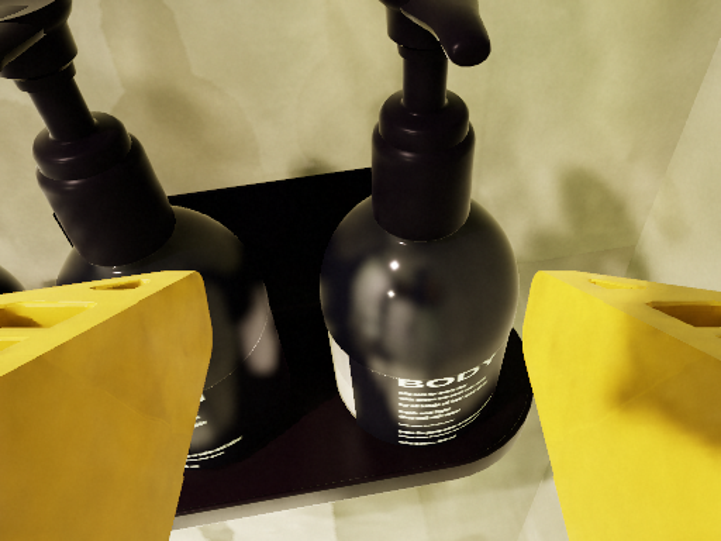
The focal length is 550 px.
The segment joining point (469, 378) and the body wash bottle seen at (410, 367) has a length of 2.4 cm.
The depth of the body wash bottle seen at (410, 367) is 16.8 cm.
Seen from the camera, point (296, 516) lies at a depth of 44.9 cm.
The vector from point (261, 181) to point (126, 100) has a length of 5.5 cm.
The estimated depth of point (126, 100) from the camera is 18.6 cm.
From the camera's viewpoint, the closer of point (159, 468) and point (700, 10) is point (159, 468).
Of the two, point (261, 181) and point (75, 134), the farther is point (261, 181).
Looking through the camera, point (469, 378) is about 18.0 cm away.
